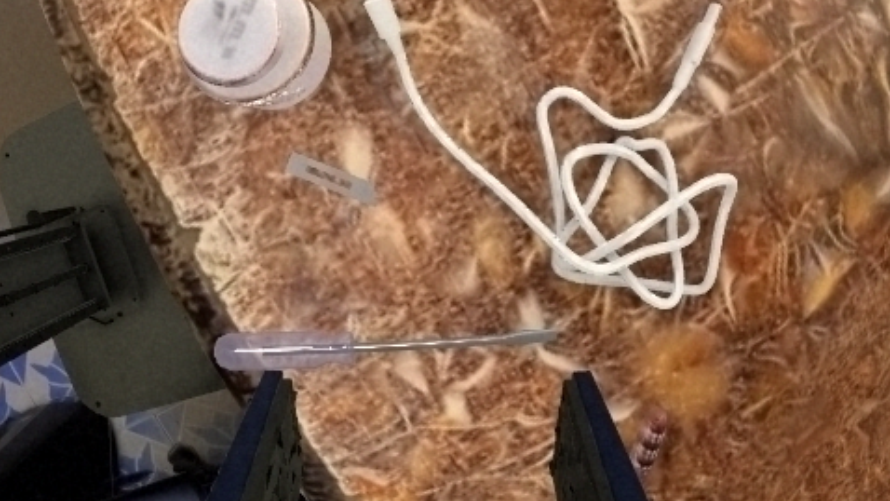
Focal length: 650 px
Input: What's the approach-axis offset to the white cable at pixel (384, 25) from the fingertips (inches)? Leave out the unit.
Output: 6.1
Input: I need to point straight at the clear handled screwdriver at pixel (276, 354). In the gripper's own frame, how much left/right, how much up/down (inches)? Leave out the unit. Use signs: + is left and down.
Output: 2.5, 2.6
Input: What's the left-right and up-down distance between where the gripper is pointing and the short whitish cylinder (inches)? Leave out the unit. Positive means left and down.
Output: 2.6, -2.7
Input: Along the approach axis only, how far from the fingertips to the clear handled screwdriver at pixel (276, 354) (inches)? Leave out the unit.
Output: 4.9
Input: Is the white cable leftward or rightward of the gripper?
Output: left
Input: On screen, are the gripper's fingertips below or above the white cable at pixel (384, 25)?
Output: below
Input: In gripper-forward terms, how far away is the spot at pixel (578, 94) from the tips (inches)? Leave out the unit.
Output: 6.3
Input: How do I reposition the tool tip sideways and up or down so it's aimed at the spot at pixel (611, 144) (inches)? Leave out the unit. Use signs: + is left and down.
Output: -3.0, -0.8
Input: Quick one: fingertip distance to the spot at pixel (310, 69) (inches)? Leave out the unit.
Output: 7.1
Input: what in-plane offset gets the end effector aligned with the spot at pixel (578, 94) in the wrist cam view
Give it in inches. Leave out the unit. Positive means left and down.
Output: -2.5, -1.5
